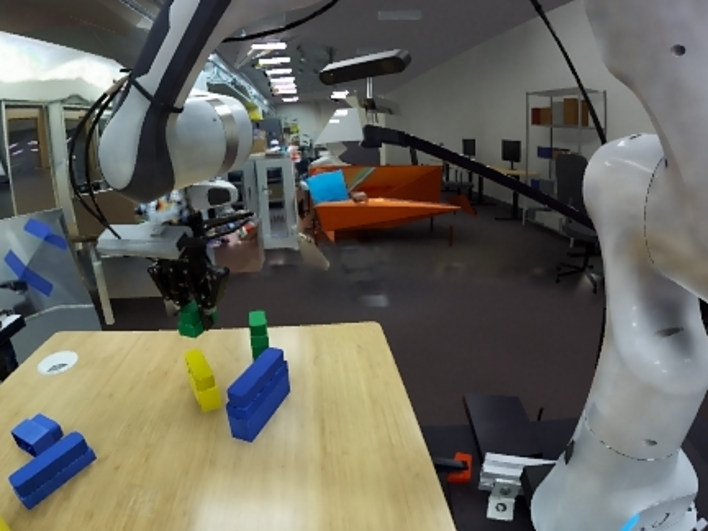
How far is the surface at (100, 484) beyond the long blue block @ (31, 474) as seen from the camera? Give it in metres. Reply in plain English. The depth of the surface at (100, 484) exceeds that of the long blue block @ (31, 474) by 0.055 m.
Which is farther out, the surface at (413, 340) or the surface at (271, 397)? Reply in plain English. Of the surface at (413, 340) and the surface at (271, 397), the one with the larger depth is the surface at (413, 340).
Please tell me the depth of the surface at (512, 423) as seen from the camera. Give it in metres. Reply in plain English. From the viewpoint of this photo, the surface at (512, 423) is 0.584 m away.
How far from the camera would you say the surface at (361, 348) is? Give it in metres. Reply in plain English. The surface at (361, 348) is at a depth of 0.713 m.
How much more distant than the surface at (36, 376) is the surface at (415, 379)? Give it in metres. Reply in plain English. The surface at (415, 379) sits deeper in the scene than the surface at (36, 376), by 1.366 m.
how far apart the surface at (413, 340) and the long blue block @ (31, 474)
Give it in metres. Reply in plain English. Measured point to point, the surface at (413, 340) and the long blue block @ (31, 474) are 2.150 m apart.
